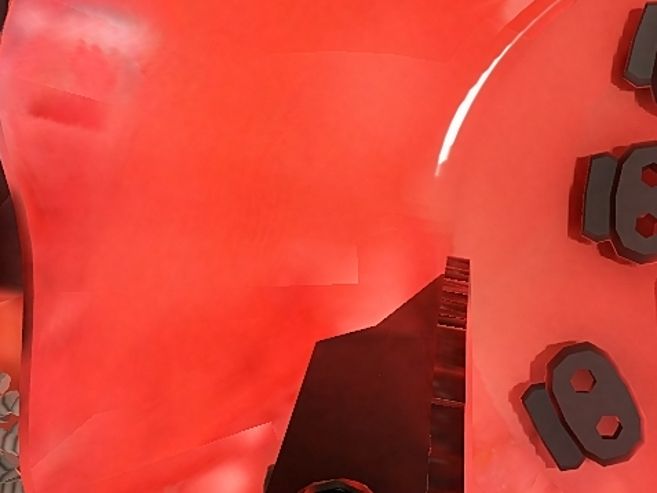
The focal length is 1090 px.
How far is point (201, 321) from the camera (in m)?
0.162
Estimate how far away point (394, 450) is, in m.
0.079
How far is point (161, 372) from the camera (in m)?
0.157
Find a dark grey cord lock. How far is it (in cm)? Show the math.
Position in the image: (613, 183)
Endpoints: (634, 143), (634, 262)
Size in the image = 262 - 143 = 119 px
Real size ~ 2.1 cm
Distance from the camera = focal length * real size / size in the image = 1090 * 2.1 / 119 = 19.2 cm
